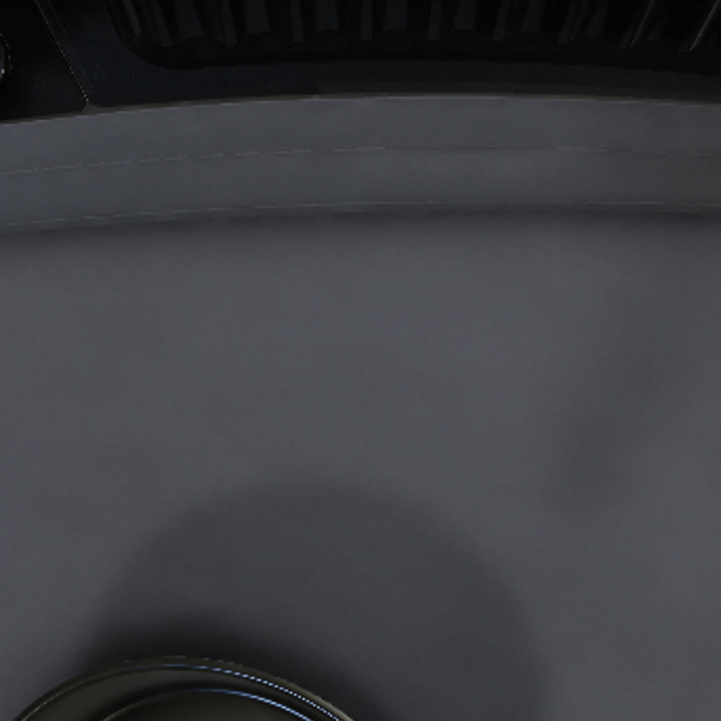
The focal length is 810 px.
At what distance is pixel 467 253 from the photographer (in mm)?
185

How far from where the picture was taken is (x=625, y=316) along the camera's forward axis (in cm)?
18.0

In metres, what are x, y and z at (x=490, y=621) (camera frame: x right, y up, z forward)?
(0.027, -0.054, 0.162)

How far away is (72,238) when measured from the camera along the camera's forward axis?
18.8 cm

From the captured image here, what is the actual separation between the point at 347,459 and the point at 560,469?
4.6 centimetres

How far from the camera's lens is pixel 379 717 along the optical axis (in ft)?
0.513

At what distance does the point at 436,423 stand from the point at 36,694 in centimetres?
10.7

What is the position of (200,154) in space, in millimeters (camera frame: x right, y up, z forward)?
(-32, 42, 159)

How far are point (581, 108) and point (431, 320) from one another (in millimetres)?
59

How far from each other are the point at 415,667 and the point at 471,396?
0.059m

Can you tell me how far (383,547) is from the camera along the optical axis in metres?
0.167

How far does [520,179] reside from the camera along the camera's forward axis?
0.564 ft

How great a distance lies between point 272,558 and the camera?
6.55 inches

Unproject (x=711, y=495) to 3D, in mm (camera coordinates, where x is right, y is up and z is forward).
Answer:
(78, -30, 168)

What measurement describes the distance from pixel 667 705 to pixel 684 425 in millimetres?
63

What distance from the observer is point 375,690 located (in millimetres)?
158

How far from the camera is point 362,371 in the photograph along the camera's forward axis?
177 millimetres
